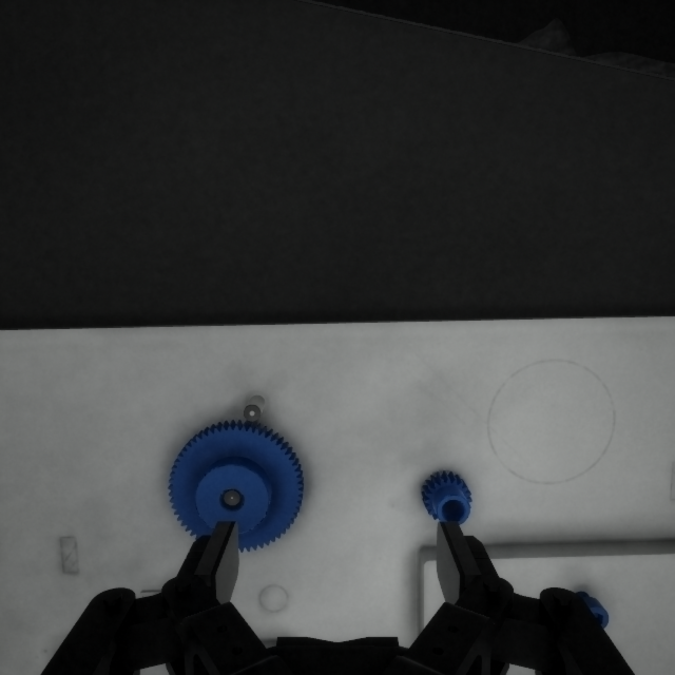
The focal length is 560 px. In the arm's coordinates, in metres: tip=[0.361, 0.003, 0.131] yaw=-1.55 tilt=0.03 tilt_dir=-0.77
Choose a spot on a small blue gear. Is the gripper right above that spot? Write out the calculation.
Small blue gear: pixel (442, 489)
Where the gripper would land: (335, 477)
Gap right in the image ≈ 0.050 m
Gap up in the image ≈ -0.001 m
Image right, in the arm's axes = (cos(yaw), sin(yaw)) = (cos(-1.55), sin(-1.55)) = (0.021, -1.000)
Image up, in the arm's axes = (-sin(yaw), cos(yaw)) = (1.000, 0.021)
Move = gap right * image right + gap up * image up = 0.050 * (0.021, -1.000) + (-0.001) * (1.000, 0.021) = (0.000, -0.050) m
Goal = tip + move = (0.361, 0.003) + (0.000, -0.050) = (0.361, -0.047) m
Length of the move = sqrt(0.000^2 + (-0.050)^2) = 0.050 m
Lined up (within 0.02 m)? 0.050 >= 0.02, so no
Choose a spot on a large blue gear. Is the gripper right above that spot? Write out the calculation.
Large blue gear: pixel (201, 466)
Where the gripper would land: (335, 477)
Gap right in the image ≈ -0.062 m
Gap up in the image ≈ 0.009 m
Image right, in the arm's axes = (cos(yaw), sin(yaw)) = (cos(-1.55), sin(-1.55)) = (0.021, -1.000)
Image up, in the arm's axes = (-sin(yaw), cos(yaw)) = (1.000, 0.021)
Move = gap right * image right + gap up * image up = -0.062 * (0.021, -1.000) + 0.009 * (1.000, 0.021) = (0.008, 0.062) m
Goal = tip + move = (0.361, 0.003) + (0.008, 0.062) = (0.369, 0.065) m
Length of the move = sqrt(0.008^2 + 0.062^2) = 0.063 m
Lined up (within 0.02 m)? 0.063 >= 0.02, so no
